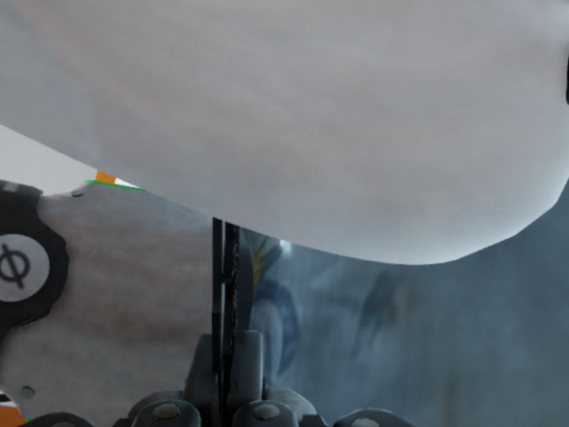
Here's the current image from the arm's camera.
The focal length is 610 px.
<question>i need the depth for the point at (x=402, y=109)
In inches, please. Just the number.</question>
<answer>3.1</answer>
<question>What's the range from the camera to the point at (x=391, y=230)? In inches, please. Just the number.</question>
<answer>3.8</answer>
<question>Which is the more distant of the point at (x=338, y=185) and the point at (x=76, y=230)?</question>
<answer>point at (x=76, y=230)</answer>
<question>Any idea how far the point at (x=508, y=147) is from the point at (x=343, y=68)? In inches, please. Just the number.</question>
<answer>1.5</answer>
